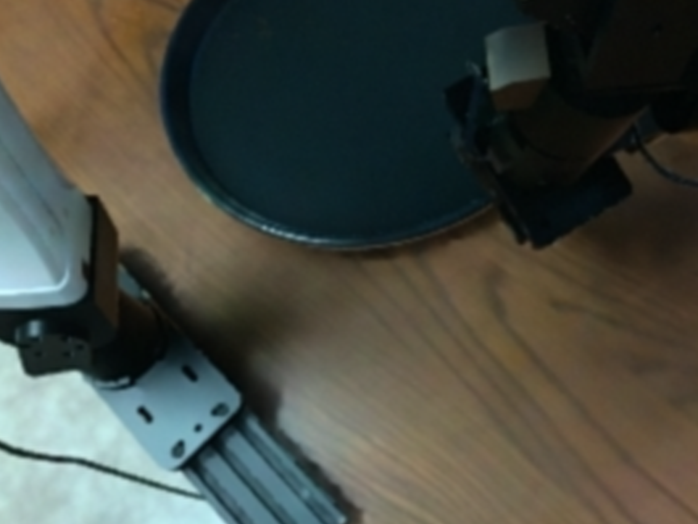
1. From where the camera stands, is the spot at pixel 298,32 or the spot at pixel 320,372 closer?
spot at pixel 320,372
2. I'd like the distance from the camera to the spot at pixel 578,304. Answer in millimeters.
467
3. i need the depth for the spot at pixel 312,514
Answer in millimeters.
429
4. is the camera less than 300 millimetres away from the spot at pixel 543,509
no
